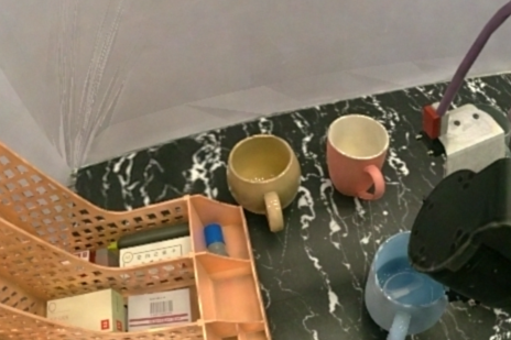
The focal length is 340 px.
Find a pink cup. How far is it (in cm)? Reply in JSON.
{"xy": [345, 138], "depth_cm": 49.4}
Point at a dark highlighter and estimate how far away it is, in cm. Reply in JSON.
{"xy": [151, 237], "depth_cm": 43.5}
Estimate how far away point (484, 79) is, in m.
0.669
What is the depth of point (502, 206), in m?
0.117
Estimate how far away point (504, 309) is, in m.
0.169
